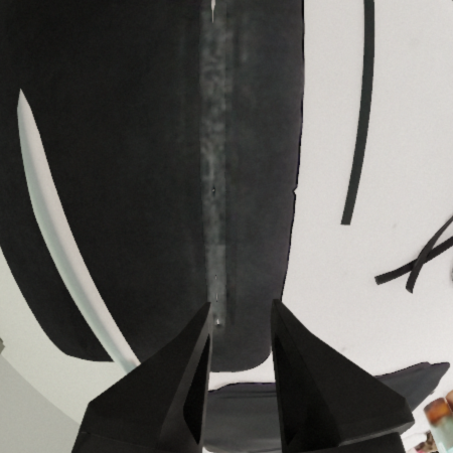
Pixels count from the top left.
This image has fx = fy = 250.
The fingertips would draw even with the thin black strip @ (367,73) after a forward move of 7.7cm.
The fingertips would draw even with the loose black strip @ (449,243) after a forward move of 6.9cm.
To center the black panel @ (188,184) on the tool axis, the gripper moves 3.5cm to the left and 3.8cm up.
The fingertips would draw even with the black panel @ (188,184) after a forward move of 7.7cm.
